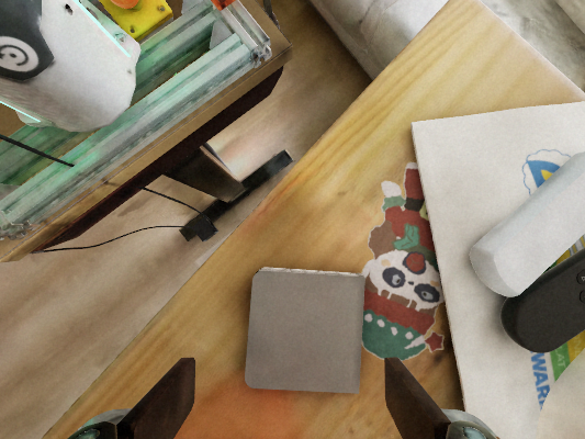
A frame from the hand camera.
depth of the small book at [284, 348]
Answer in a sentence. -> I'd estimate 135mm.
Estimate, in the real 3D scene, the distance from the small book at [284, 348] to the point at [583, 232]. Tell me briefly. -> Approximately 198mm.
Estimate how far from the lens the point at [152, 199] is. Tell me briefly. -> Close to 1122mm.
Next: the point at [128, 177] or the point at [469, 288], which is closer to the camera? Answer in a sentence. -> The point at [469, 288] sits closer.
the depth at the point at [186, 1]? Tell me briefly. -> 354mm.
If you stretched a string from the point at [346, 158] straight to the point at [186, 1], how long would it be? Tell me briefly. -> Around 414mm.
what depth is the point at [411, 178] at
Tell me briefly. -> Roughly 155mm from the viewpoint.
